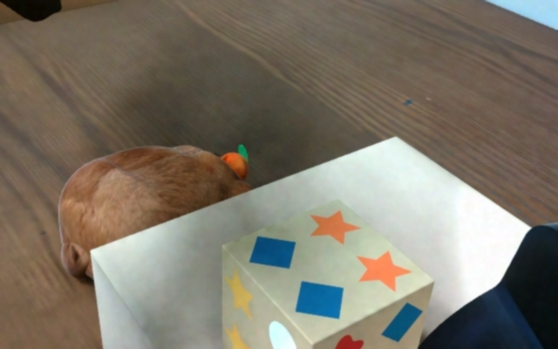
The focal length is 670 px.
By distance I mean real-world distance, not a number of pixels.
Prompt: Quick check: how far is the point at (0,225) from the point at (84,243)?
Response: 10.6 centimetres

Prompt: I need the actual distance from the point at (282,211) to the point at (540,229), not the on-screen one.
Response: 22.0 centimetres

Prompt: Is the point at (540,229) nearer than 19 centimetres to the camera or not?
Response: yes

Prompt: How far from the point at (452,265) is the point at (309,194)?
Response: 7.6 centimetres

